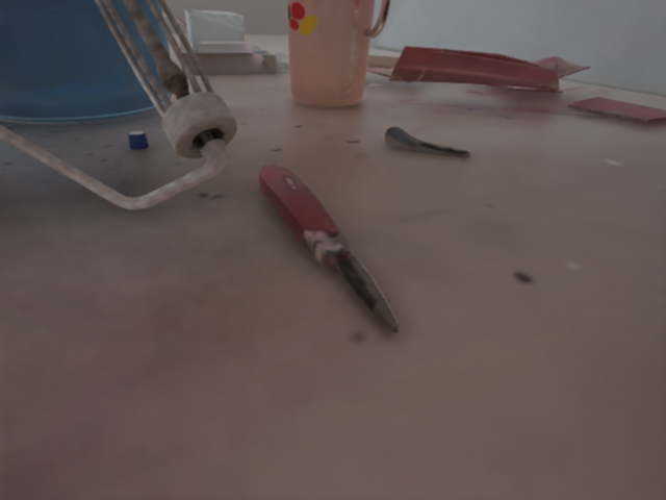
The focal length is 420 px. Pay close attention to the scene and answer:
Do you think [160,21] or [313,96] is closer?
[160,21]

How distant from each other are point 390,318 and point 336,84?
549 mm

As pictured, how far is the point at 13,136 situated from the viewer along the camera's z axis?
248 millimetres

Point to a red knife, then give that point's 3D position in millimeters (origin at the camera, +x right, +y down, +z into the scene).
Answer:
[334,254], at (1, 3, 255)

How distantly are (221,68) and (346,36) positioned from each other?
1.347 feet

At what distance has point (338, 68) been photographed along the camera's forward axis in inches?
25.92

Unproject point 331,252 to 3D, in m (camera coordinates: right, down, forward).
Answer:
(-0.001, 0.002, 0.255)

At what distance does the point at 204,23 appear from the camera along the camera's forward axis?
3.116ft

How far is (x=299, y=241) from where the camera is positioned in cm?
28.6

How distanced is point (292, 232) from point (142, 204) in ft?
0.326

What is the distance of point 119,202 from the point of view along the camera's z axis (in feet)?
0.773

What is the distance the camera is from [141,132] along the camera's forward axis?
1.491 feet

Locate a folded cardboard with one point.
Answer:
[418, 68]

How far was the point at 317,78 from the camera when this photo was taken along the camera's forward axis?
2.186 feet

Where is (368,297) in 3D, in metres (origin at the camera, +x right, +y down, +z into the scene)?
(0.019, 0.025, 0.225)

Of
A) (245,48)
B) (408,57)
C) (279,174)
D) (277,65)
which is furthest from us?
(277,65)

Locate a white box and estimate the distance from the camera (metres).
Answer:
[205,26], 0.954 metres

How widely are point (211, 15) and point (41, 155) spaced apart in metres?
0.858

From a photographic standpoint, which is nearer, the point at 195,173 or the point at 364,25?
the point at 195,173

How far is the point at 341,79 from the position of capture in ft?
2.196

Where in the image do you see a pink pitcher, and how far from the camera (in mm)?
[326,57], 649 mm
